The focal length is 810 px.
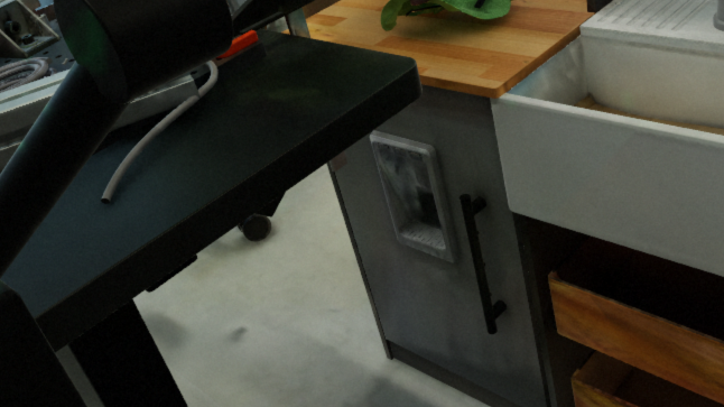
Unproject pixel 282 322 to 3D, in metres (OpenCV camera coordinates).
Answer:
(-0.143, 0.217, 1.513)

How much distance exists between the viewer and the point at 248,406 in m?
1.356

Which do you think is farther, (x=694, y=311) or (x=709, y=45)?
(x=694, y=311)

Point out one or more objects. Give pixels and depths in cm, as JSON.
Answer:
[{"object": "grey cable", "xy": [119, 176], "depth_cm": 52.6}, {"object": "green towel", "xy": [477, 5], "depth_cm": 95.7}]

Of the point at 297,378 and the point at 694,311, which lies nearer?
the point at 694,311

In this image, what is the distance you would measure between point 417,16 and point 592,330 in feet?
1.486

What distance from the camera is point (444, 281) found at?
1108 mm

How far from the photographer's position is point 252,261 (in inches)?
66.98

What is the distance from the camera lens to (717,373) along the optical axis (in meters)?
0.829

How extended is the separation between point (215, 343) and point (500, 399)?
56.9 cm

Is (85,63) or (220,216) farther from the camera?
(220,216)

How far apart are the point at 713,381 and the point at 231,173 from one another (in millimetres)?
599

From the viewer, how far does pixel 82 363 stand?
75.6 cm

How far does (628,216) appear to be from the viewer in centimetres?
78.6

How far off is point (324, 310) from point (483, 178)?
2.169 feet

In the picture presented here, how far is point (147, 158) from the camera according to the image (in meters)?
0.557

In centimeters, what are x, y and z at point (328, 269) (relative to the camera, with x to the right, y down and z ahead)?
(-6.4, 13.0, 161.3)

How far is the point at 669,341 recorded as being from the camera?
33.70 inches
